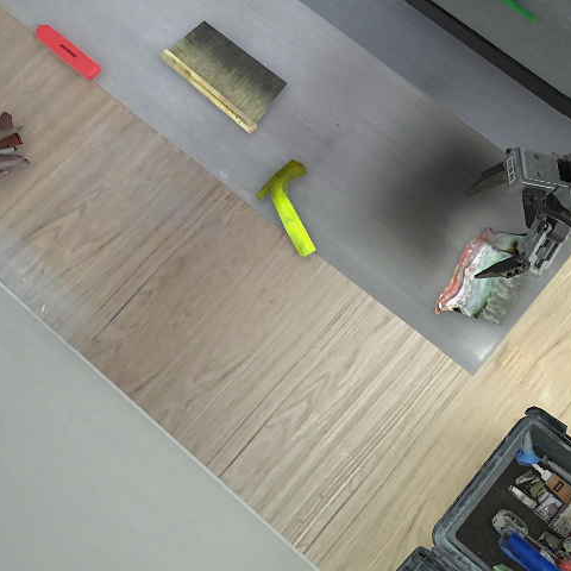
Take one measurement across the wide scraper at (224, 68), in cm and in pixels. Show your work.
Actual span ≈ 9.5 cm
Endpoints: (204, 95), (241, 48)
Apparent span = √((241 - 204)² + (95 - 48)²) = 60 px
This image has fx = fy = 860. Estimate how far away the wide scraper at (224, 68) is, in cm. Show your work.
Distance = focal length · actual span / apparent span = 860 · 9.5 / 60 = 136.2 cm
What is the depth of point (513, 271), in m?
0.895
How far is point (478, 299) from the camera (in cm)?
121.3
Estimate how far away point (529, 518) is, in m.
1.119
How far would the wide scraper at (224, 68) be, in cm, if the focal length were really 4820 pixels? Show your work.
Distance = focal length · actual span / apparent span = 4820 · 9.5 / 60 = 763.2 cm
